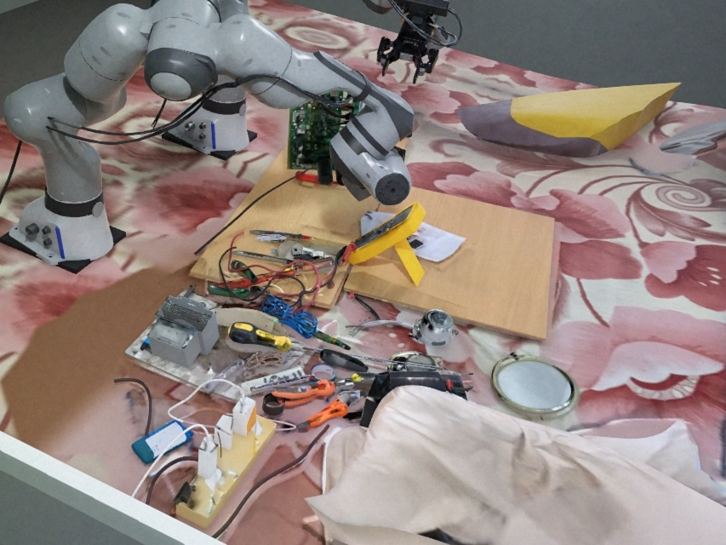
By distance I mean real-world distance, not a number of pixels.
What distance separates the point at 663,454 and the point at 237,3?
55.02 inches

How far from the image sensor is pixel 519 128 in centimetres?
234.2

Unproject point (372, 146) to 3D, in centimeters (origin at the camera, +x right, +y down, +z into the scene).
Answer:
(1.8, -23.9, 152.3)

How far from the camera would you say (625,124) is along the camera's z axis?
2.436 m

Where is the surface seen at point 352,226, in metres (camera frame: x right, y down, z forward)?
(-0.025, -0.110, 1.934)

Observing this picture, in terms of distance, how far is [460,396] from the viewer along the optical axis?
141.7cm

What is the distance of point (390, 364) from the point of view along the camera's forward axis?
5.124 feet

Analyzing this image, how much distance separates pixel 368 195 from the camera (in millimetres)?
1684

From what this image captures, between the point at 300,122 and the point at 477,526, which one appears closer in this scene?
the point at 477,526

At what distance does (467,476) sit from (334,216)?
900 mm

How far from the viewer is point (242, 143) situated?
85.17 inches

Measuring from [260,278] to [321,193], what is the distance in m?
0.414

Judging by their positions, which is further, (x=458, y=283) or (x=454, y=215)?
(x=454, y=215)

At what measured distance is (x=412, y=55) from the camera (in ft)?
6.185

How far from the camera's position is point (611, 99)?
2506mm

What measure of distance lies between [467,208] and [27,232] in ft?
3.490

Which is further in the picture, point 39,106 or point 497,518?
point 39,106
